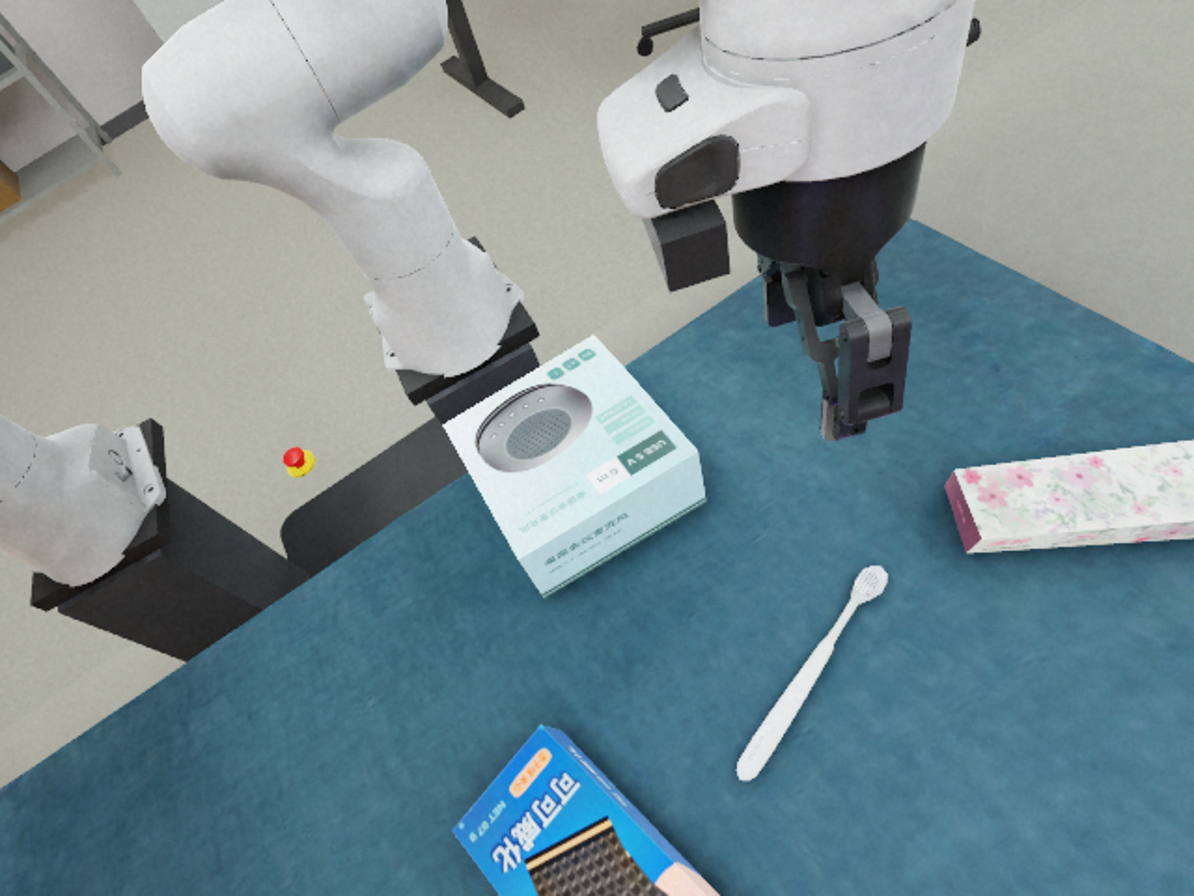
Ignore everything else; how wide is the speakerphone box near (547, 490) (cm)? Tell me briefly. 16.7 cm
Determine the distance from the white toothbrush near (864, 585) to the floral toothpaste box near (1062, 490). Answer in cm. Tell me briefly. Approximately 15.3 cm.
